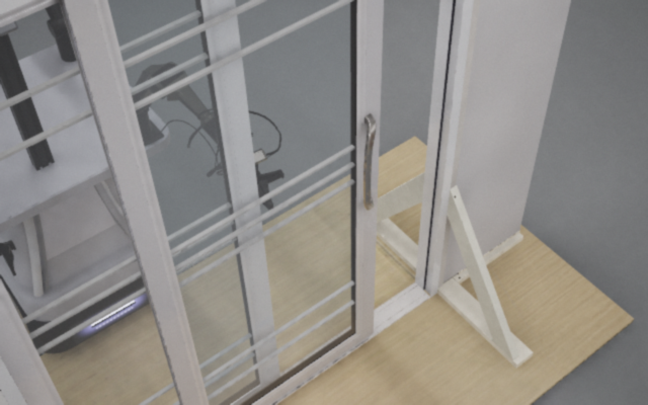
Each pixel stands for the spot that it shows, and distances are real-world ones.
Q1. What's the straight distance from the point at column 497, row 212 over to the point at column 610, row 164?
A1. About 0.80 meters

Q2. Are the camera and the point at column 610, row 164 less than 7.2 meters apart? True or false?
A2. True

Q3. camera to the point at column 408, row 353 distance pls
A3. About 3.23 meters

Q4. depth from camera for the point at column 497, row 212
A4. About 3.30 meters

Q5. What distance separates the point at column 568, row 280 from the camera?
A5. About 3.42 meters

